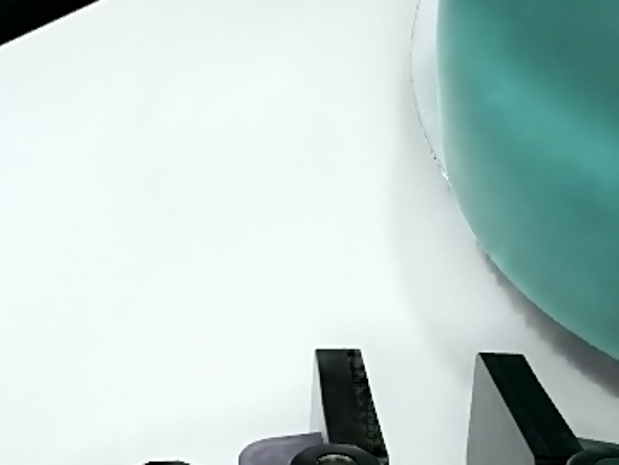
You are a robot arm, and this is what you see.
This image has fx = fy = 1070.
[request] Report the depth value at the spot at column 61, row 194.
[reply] Roughly 28.3 centimeters from the viewpoint.
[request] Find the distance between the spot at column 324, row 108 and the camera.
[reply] The depth is 27.4 centimeters.
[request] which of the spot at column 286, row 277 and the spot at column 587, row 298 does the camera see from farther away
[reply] the spot at column 286, row 277
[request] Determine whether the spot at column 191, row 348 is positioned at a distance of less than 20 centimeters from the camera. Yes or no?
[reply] no
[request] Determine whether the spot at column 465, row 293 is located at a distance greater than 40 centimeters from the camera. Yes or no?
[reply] no
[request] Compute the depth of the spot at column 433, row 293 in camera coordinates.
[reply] The camera is 23.0 centimeters from the spot at column 433, row 293.
